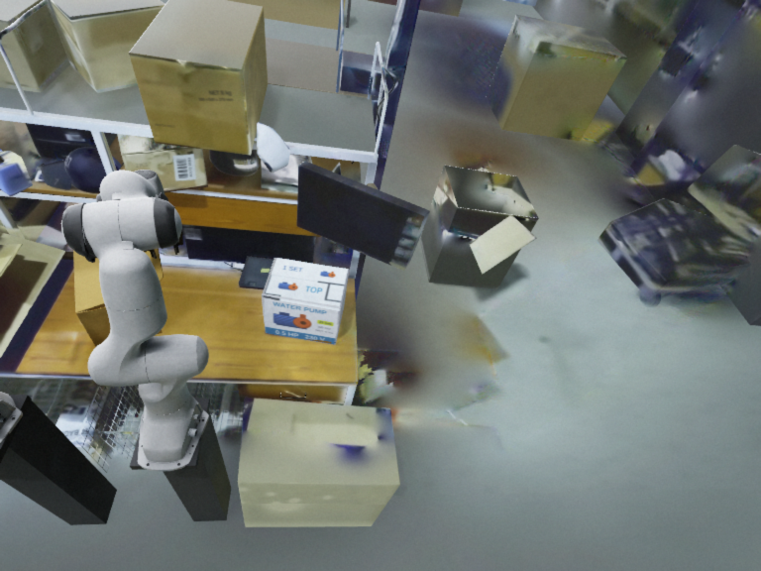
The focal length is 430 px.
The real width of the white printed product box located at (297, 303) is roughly 30 centimetres.
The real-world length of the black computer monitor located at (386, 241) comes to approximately 44 centimetres.
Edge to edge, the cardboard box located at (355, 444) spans 58 centimetres.
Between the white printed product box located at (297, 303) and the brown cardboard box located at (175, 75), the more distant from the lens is the white printed product box.
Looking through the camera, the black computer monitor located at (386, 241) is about 147 centimetres away.
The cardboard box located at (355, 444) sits 166 centimetres from the camera.
